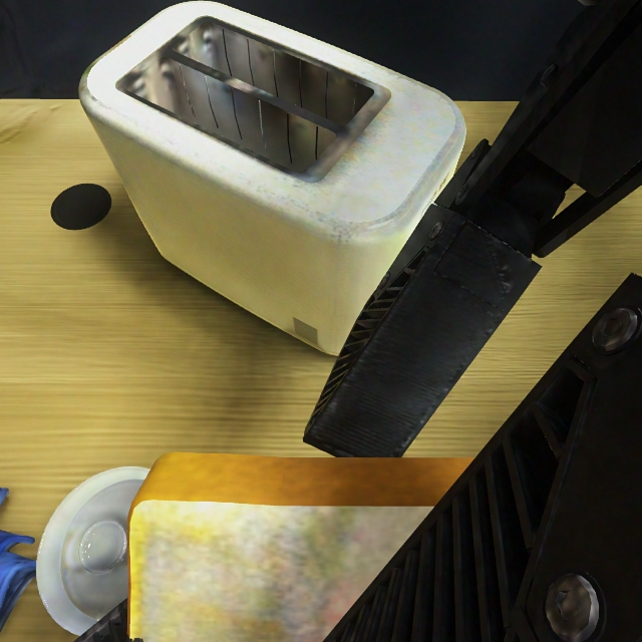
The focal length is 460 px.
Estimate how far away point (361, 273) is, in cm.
25.5
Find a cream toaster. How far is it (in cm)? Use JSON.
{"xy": [284, 141], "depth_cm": 28.7}
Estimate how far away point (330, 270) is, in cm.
25.5
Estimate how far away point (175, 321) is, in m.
0.387
